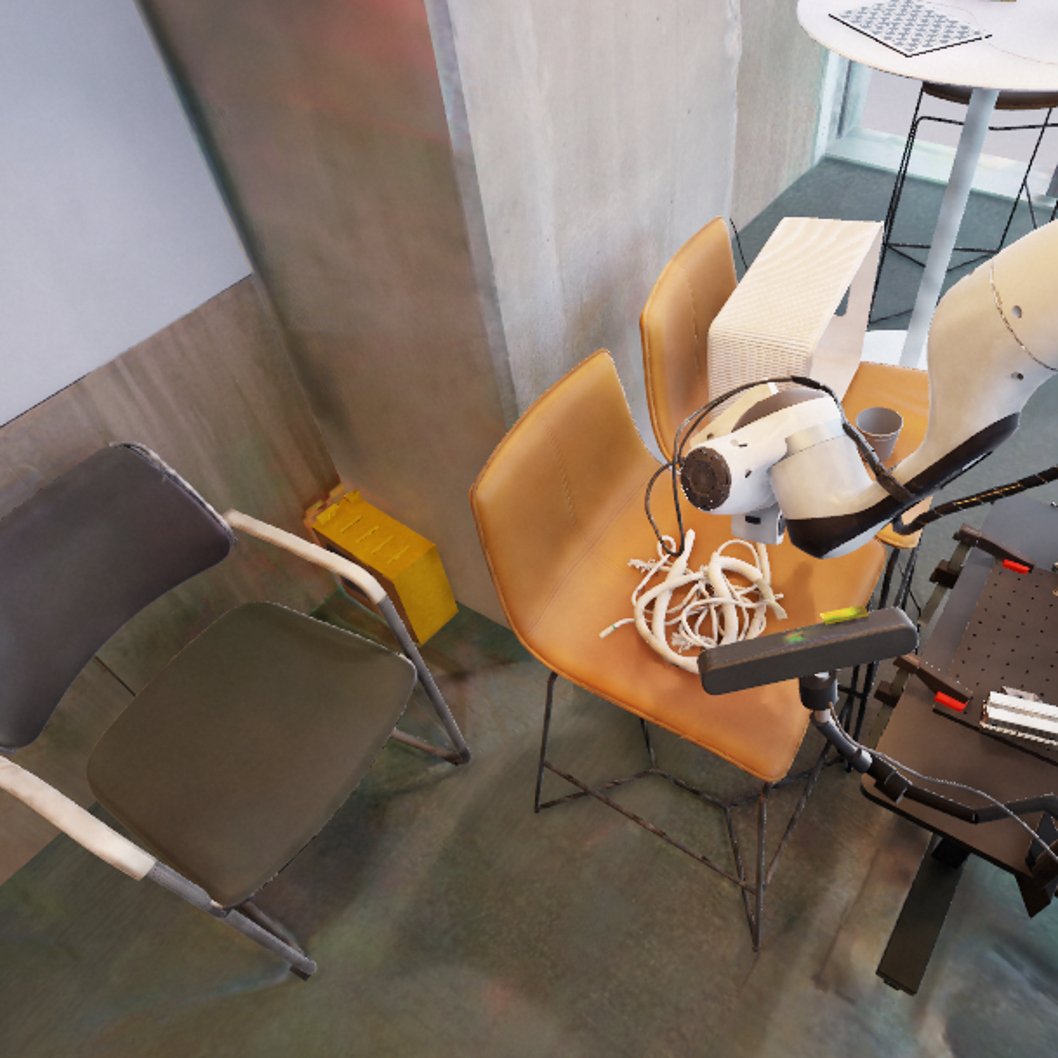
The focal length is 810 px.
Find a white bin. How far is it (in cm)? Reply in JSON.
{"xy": [794, 325], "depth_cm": 116.0}
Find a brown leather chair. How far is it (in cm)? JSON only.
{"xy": [588, 516], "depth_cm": 128.4}
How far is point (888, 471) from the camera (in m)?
0.779
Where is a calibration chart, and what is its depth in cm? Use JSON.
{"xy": [883, 19], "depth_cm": 176.1}
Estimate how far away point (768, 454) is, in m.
0.841
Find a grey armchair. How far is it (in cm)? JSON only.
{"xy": [28, 601], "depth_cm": 128.3}
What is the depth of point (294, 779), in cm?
137.3
